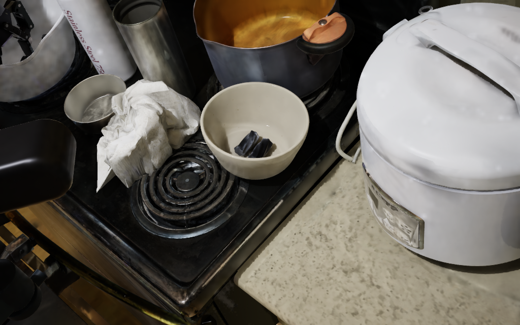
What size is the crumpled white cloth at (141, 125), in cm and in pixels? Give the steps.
Actual size ≈ 17.5 cm
Edge pixels: (97, 170), (176, 92)
Apparent size = √((176 - 97)² + (170 - 92)²) = 111 px
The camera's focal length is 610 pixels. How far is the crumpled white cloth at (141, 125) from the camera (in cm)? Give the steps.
Depth = focal length · actual size / apparent size = 610 · 17.5 / 111 = 96.2 cm
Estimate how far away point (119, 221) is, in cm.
91.9
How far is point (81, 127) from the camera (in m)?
1.02
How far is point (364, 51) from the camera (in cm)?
103.2
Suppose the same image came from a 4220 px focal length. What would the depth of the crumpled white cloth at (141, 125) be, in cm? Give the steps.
Depth = focal length · actual size / apparent size = 4220 · 17.5 / 111 = 665.3 cm
